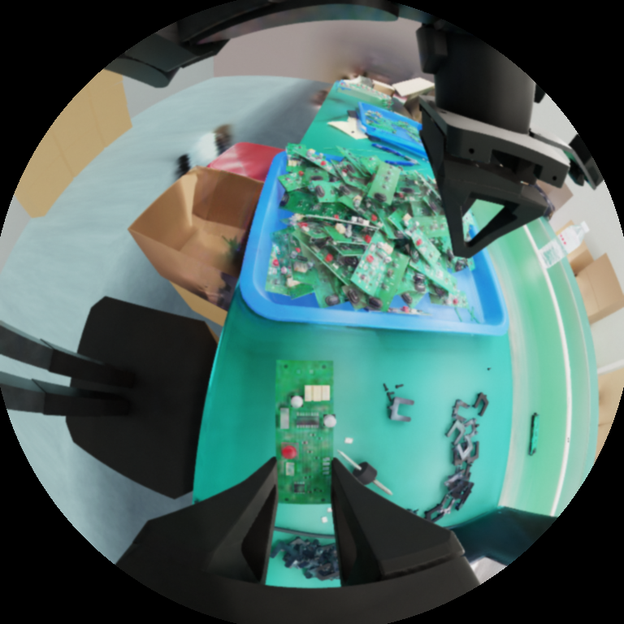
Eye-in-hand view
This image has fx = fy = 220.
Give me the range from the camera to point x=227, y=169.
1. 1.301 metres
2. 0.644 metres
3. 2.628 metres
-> 2
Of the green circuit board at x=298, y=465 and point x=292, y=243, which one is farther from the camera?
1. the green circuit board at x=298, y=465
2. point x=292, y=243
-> 2
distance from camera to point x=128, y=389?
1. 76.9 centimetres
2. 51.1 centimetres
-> 2
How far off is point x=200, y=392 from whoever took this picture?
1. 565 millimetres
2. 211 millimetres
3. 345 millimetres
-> 1
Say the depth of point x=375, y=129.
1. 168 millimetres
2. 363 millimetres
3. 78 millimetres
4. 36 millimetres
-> 2
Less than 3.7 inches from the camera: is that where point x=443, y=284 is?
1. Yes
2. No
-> 2
